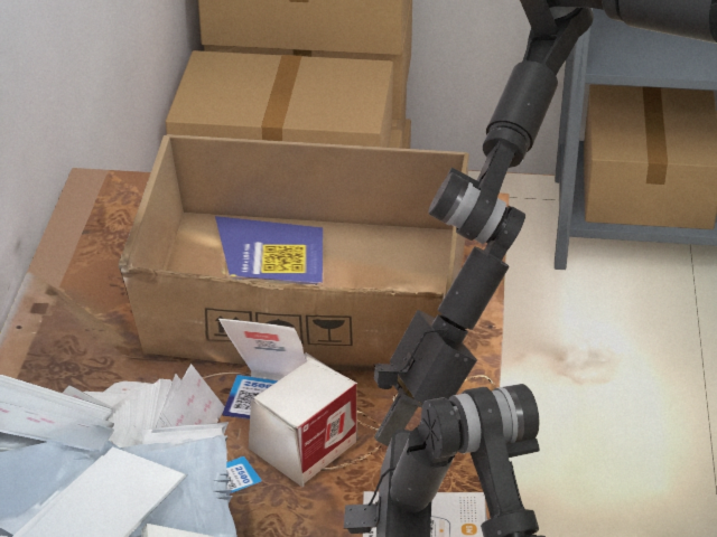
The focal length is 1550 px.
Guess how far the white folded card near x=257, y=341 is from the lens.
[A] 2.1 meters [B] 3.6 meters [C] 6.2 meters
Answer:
A
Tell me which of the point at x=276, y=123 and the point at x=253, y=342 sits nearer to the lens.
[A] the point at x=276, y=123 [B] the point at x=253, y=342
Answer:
B
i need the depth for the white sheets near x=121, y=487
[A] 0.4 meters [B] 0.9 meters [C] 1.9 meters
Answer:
C
